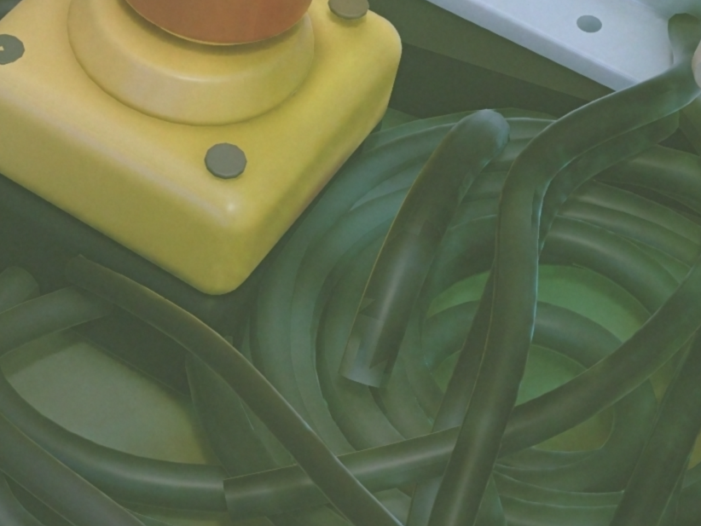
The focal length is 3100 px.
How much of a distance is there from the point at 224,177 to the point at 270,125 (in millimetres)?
20

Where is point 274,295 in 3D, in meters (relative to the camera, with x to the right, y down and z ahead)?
(-0.016, 0.007, 0.658)

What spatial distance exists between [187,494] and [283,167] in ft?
0.230

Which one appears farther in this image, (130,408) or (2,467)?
(130,408)

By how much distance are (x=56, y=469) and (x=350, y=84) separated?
113mm

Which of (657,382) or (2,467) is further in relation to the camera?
(657,382)

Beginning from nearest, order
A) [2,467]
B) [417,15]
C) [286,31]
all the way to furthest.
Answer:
[2,467], [286,31], [417,15]

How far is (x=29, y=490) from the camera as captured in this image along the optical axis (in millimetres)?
602

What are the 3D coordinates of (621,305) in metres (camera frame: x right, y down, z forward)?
(0.061, 0.010, 0.700)

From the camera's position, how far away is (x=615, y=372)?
62.1 centimetres

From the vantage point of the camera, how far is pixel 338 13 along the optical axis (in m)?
0.663

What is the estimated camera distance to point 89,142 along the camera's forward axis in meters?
0.638

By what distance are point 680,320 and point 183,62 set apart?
11.5 centimetres

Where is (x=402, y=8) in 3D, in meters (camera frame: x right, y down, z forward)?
(0.012, -0.060, 0.727)

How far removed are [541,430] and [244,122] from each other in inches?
3.60

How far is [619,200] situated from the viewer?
0.696 m

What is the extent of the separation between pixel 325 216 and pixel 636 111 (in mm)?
71

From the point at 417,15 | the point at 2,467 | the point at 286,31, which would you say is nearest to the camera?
the point at 2,467

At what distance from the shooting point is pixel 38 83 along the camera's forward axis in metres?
0.642

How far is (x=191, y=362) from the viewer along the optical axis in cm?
65.1

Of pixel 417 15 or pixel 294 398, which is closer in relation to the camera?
pixel 294 398

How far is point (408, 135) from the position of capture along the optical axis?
697 millimetres

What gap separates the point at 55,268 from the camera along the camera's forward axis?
66.4cm
